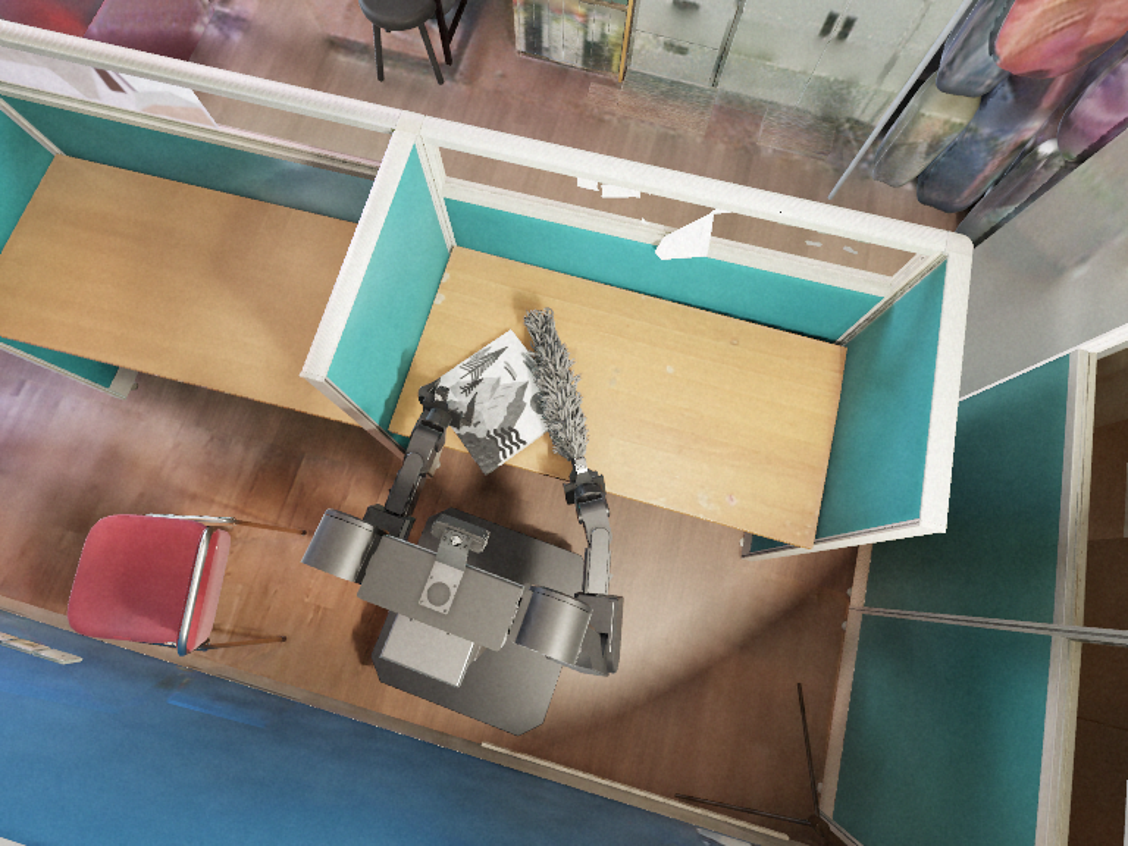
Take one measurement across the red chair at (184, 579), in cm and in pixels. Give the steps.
Real size ≈ 40.3 cm
Endpoints: (172, 647), (197, 515)
Size in the image = √((197 − 172)² + (647 − 515)²) = 134 px
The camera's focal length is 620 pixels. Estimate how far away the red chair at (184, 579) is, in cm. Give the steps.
Distance from the camera = focal length × real size ÷ size in the image = 620 × 40.3 ÷ 134 = 186.5 cm
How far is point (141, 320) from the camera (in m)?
1.771
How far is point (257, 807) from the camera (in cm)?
130.8
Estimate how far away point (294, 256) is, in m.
1.831
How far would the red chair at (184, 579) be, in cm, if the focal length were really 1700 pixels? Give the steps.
Distance from the camera = focal length × real size ÷ size in the image = 1700 × 40.3 ÷ 134 = 511.3 cm
